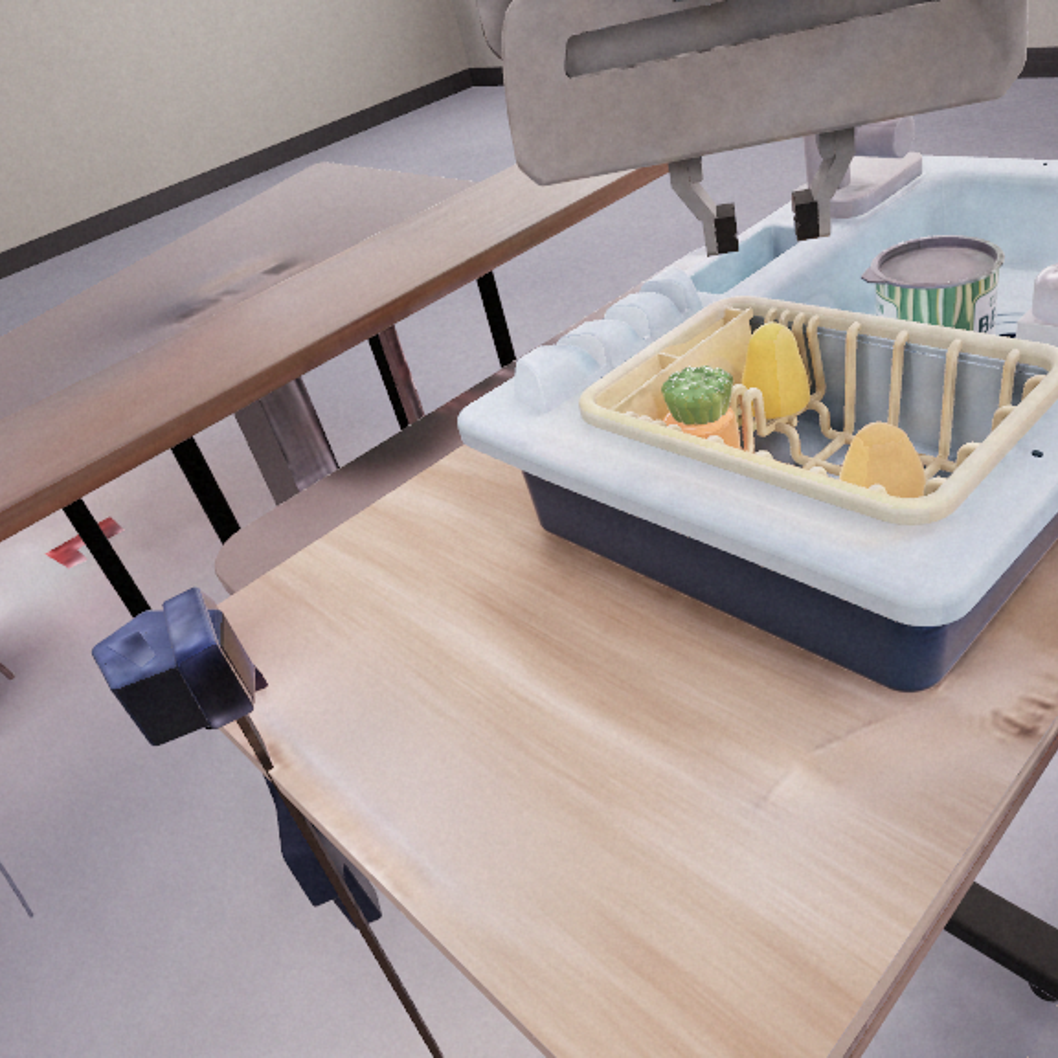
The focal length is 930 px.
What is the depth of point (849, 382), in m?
0.45
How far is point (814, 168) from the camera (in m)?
0.57
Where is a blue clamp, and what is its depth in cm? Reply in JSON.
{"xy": [175, 647], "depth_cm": 37.6}
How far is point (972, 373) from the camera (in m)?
0.41
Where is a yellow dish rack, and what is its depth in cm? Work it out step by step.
Position in the image: (623, 410)
Edges: (608, 373), (1017, 441)
Size in pixels = √((1017 − 608)² + (441 − 373)²) = 415 px
Real size ≈ 18.6 cm
Distance = focal length × real size / size in pixels = 930 × 18.6 / 415 = 41.7 cm
